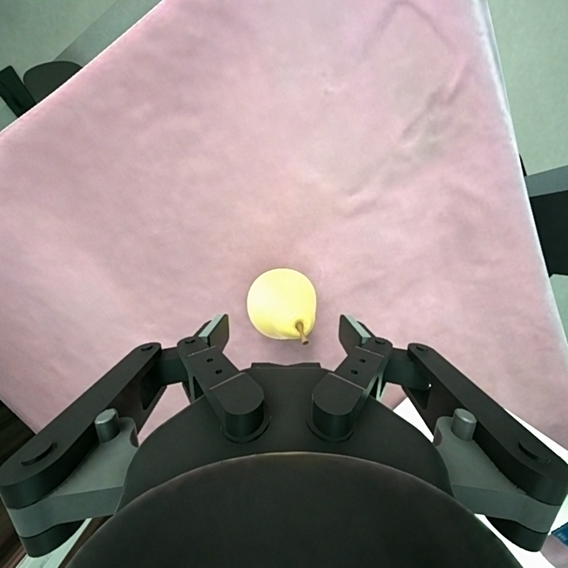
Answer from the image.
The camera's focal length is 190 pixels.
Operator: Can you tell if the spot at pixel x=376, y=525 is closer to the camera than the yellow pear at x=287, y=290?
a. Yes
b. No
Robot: a. Yes
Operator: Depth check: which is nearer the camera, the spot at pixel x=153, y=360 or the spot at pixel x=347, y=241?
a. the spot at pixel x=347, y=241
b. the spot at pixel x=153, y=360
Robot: b. the spot at pixel x=153, y=360
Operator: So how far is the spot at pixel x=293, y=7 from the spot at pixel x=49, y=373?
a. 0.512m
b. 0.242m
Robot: a. 0.512m
